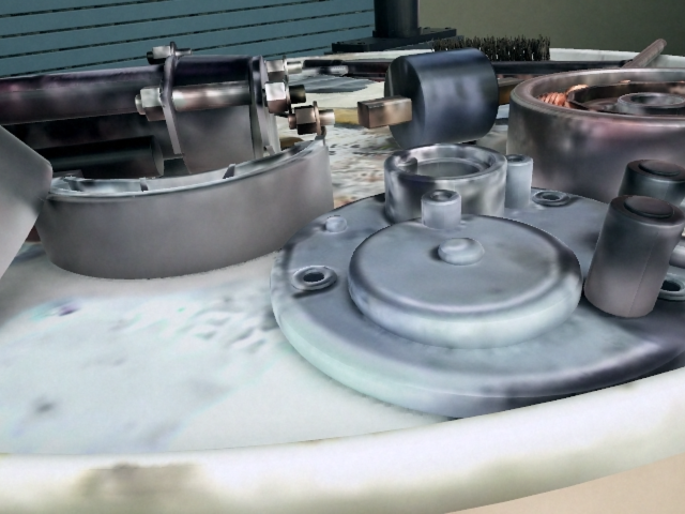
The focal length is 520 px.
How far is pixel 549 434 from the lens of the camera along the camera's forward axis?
7.9 centimetres

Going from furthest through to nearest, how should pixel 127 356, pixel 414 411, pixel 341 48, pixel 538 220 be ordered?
pixel 341 48
pixel 538 220
pixel 127 356
pixel 414 411

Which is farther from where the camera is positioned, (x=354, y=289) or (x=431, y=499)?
(x=354, y=289)

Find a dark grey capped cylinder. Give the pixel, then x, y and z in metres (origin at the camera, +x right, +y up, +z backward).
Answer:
(633, 283), at (0.063, -0.006, -0.110)

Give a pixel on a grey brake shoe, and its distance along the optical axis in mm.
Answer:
(287, 183), 172 mm

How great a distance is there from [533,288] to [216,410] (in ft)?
0.25

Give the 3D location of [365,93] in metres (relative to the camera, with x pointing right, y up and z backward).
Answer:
(0.018, 0.123, -0.389)

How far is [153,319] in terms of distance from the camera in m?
0.15

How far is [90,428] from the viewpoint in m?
0.11

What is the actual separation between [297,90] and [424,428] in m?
0.17

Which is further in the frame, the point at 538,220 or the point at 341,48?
the point at 341,48

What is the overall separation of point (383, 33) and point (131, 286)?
2.088ft

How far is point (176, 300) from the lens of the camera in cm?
15.5

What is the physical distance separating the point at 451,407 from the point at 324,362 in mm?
30

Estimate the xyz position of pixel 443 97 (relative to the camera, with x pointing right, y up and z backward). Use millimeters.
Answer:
(47, 74, -238)

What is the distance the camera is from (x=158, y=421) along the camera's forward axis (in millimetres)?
111

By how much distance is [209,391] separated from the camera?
118 mm

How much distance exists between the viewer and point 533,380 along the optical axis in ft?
0.33

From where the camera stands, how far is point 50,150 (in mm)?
240
